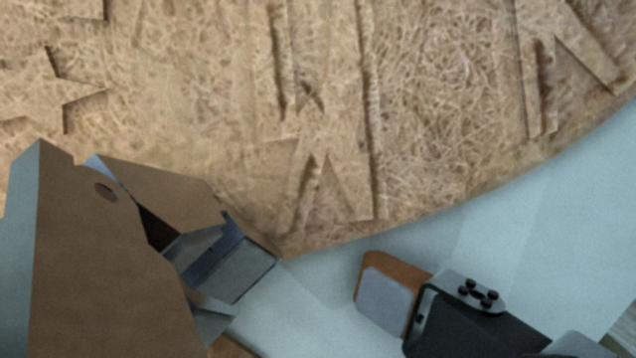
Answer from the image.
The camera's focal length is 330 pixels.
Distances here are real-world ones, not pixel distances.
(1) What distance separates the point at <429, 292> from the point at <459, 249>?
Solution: Approximately 3.5 centimeters
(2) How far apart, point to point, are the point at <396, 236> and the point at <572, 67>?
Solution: Approximately 9.9 centimeters
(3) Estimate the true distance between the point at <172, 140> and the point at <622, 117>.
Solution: Approximately 19.2 centimeters
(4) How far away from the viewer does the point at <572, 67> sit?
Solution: Approximately 13.2 centimeters
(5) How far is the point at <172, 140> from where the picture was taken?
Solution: Approximately 14.1 centimeters
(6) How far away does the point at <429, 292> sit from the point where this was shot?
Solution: Approximately 13.7 centimeters
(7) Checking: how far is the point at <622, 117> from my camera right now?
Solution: Approximately 14.3 centimeters
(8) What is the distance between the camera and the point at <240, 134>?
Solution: Approximately 14.0 centimeters
